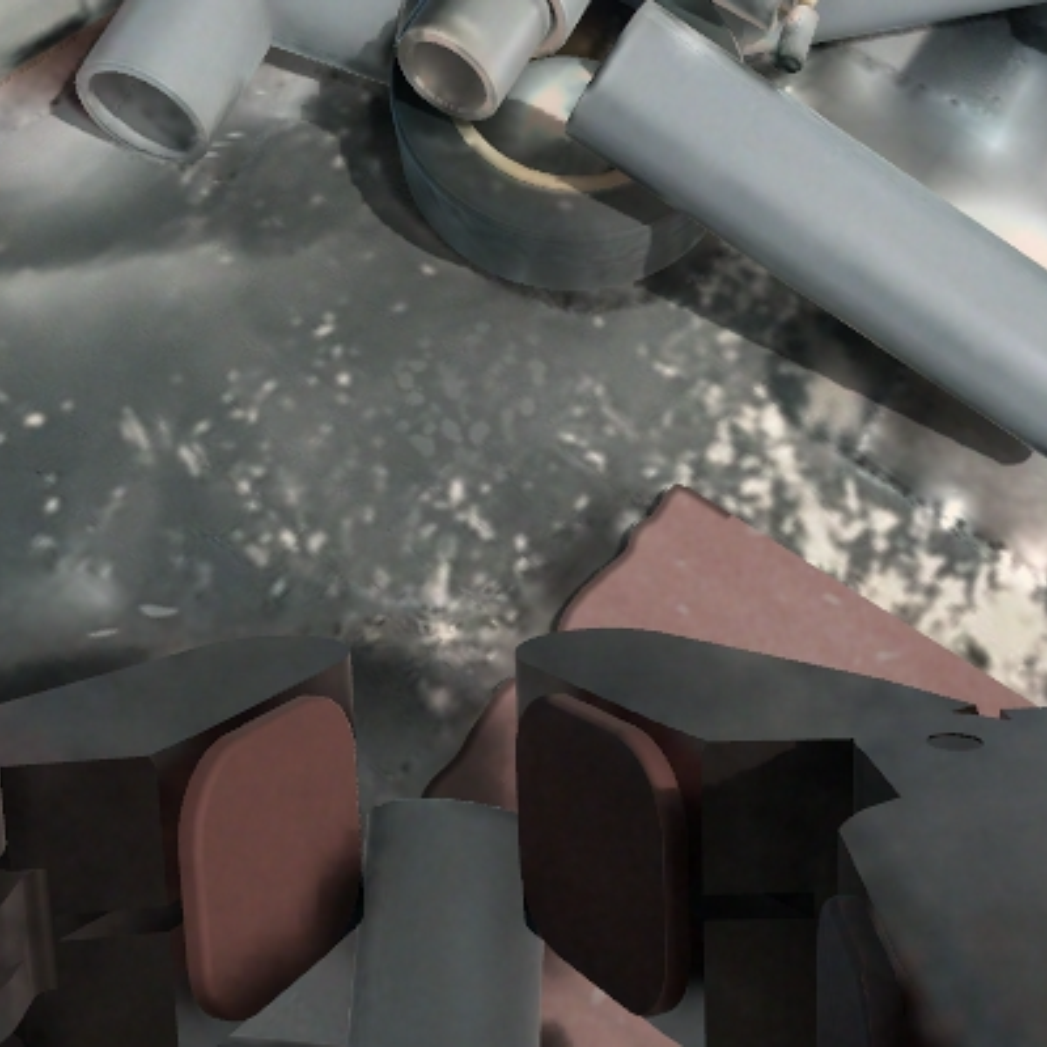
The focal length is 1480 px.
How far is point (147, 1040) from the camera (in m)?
0.144
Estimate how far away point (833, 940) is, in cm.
10.4
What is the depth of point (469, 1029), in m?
0.168
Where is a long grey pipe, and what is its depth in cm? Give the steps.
Position in the image: (982, 333)
Endpoints: (814, 300), (902, 170)
Size in pixels = sqrt((902 - 814)^2 + (300 - 170)^2) = 157 px
Physical size ≈ 2.5 cm
Depth = focal length * physical size / size in pixels = 1480 * 2.5 / 157 = 23.6 cm
